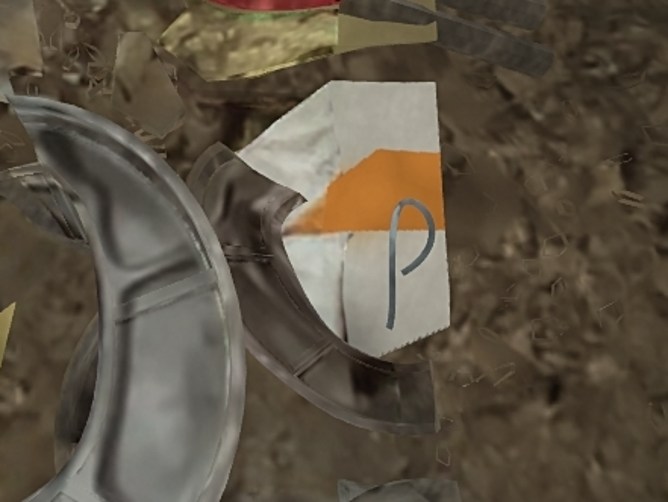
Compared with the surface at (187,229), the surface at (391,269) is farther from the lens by 0.081 meters.
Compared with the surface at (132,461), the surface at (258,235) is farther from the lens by 0.101 meters.
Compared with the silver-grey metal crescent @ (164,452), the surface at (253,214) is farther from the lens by 0.101 meters.
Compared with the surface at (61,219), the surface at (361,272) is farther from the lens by 0.035 meters.
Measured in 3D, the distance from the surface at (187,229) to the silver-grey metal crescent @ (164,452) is 0.054 meters.
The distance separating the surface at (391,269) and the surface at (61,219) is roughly 0.126 meters.
